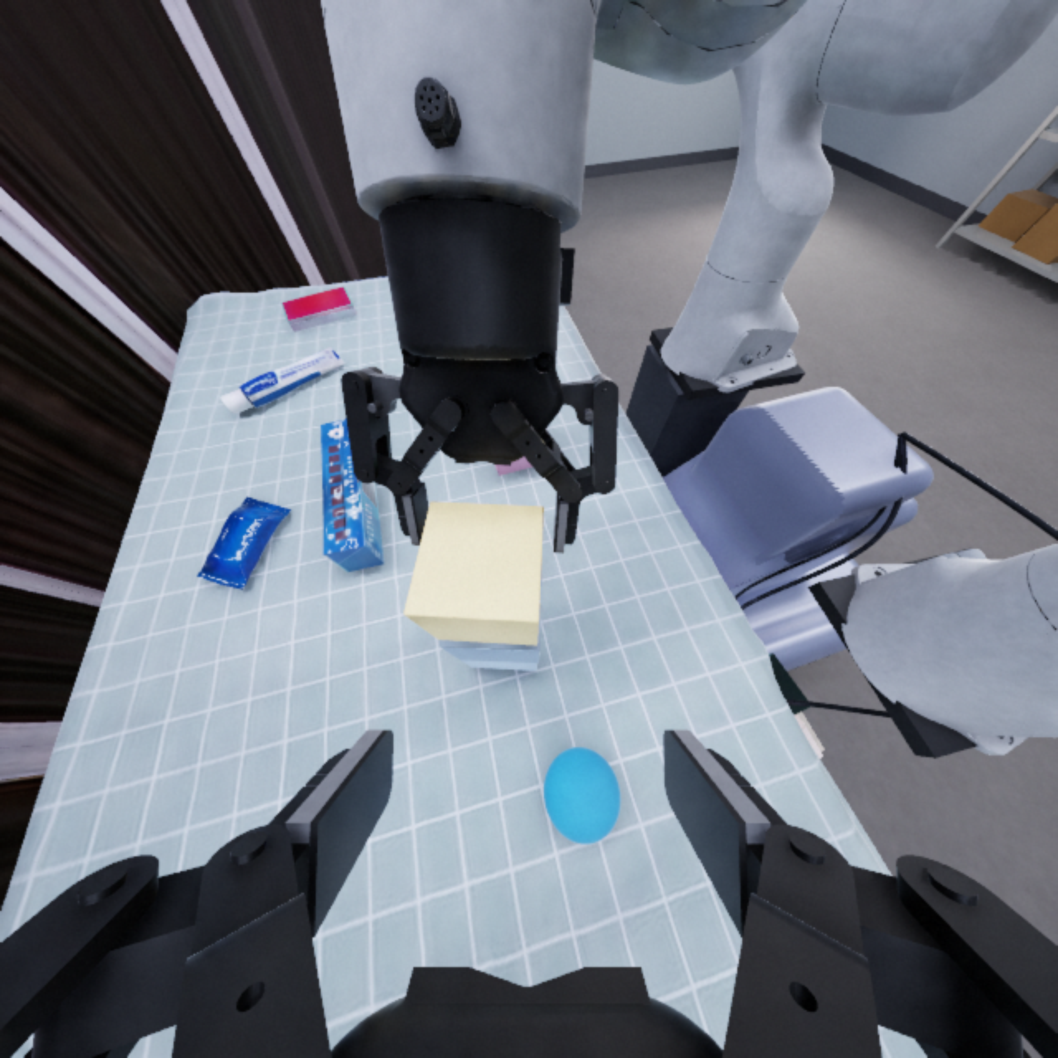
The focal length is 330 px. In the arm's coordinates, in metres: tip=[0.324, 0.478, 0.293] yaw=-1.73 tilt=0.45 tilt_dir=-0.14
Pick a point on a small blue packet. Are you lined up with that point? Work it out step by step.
Small blue packet: at (248, 548)
Spot straight below the gripper: (531, 720)
Error right in the picture ≈ -0.337 m
Error up in the picture ≈ 0.181 m
Picture right, in the arm's axes = (cos(yaw), sin(yaw)) = (cos(-1.73), sin(-1.73)) = (-0.159, -0.987)
Picture up, in the arm's axes = (-sin(yaw), cos(yaw)) = (0.987, -0.159)
Move = error right × picture right + error up × picture up = -0.337 × (-0.159, -0.987) + 0.181 × (0.987, -0.159) = (0.232, 0.304) m
New position = tip + move = (0.324, 0.478) + (0.232, 0.304) = (0.556, 0.782) m
Distance to move = √(0.232² + 0.304²) = 0.382 m
Lined up (within 0.02 m)? 0.382 ≥ 0.02, so no
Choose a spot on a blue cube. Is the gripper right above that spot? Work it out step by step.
Blue cube: at (493, 648)
Spot straight below the gripper: (531, 720)
Error right in the picture ≈ -0.025 m
Error up in the picture ≈ 0.048 m
Picture right, in the arm's axes = (cos(yaw), sin(yaw)) = (cos(-1.73), sin(-1.73)) = (-0.159, -0.987)
Picture up, in the arm's axes = (-sin(yaw), cos(yaw)) = (0.987, -0.159)
Move = error right × picture right + error up × picture up = -0.025 × (-0.159, -0.987) + 0.048 × (0.987, -0.159) = (0.051, 0.017) m
New position = tip + move = (0.324, 0.478) + (0.051, 0.017) = (0.375, 0.495) m
Distance to move = √(0.051² + 0.017²) = 0.054 m
Lined up (within 0.02 m)? 0.054 ≥ 0.02, so no
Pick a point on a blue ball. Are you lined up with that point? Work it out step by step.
Blue ball: at (576, 797)
Spot straight below the gripper: (531, 720)
Error right in the picture ≈ 0.034 m
Error up in the picture ≈ -0.049 m
Picture right, in the arm's axes = (cos(yaw), sin(yaw)) = (cos(-1.73), sin(-1.73)) = (-0.159, -0.987)
Picture up, in the arm's axes = (-sin(yaw), cos(yaw)) = (0.987, -0.159)
Move = error right × picture right + error up × picture up = 0.034 × (-0.159, -0.987) + (-0.049) × (0.987, -0.159) = (-0.054, -0.026) m
New position = tip + move = (0.324, 0.478) + (-0.054, -0.026) = (0.270, 0.452) m
Distance to move = √((-0.054)² + (-0.026)²) = 0.060 m
Lined up (within 0.02 m)? 0.060 ≥ 0.02, so no
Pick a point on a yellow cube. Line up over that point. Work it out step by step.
Yellow cube: at (470, 586)
Spot straight below the gripper: (531, 720)
Error right in the picture ≈ -0.031 m
Error up in the picture ≈ 0.069 m
Picture right, in the arm's axes = (cos(yaw), sin(yaw)) = (cos(-1.73), sin(-1.73)) = (-0.159, -0.987)
Picture up, in the arm's axes = (-sin(yaw), cos(yaw)) = (0.987, -0.159)
Move = error right × picture right + error up × picture up = -0.031 × (-0.159, -0.987) + 0.069 × (0.987, -0.159) = (0.073, 0.020) m
New position = tip + move = (0.324, 0.478) + (0.073, 0.020) = (0.397, 0.498) m
Distance to move = √(0.073² + 0.020²) = 0.076 m
Lined up before moving (within 0.02 m)? 0.076 ≥ 0.02, so no
